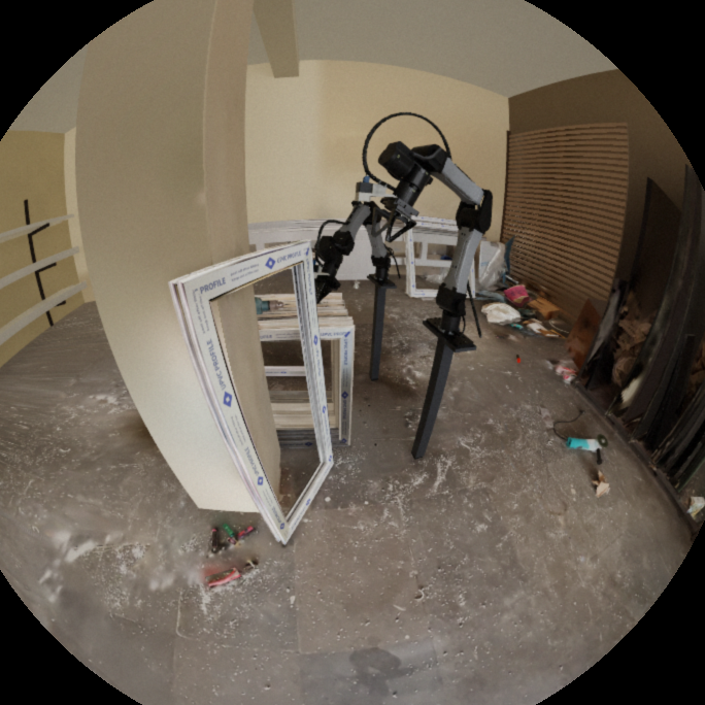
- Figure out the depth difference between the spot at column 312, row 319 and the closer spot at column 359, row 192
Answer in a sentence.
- The distance from the camera to the spot at column 312, row 319 minus the distance to the spot at column 359, row 192 comes out to 0.245 meters.
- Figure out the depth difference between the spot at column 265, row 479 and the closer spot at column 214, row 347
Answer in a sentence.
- The distance from the camera to the spot at column 265, row 479 minus the distance to the spot at column 214, row 347 comes out to 0.197 meters.
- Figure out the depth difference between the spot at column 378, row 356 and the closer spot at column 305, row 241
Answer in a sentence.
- The distance from the camera to the spot at column 378, row 356 minus the distance to the spot at column 305, row 241 comes out to 0.912 meters.
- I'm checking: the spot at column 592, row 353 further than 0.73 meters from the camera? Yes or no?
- yes
